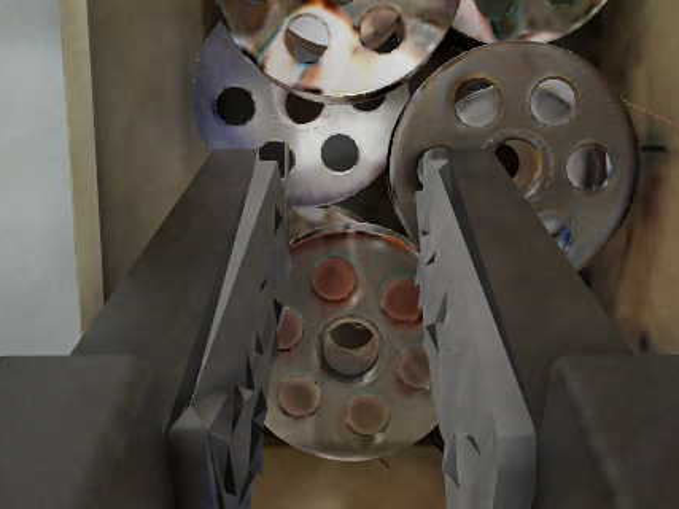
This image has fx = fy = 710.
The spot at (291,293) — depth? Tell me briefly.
About 0.077 metres.
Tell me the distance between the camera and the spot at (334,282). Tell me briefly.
About 0.077 metres.
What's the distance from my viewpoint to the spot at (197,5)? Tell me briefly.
Depth: 0.091 metres.
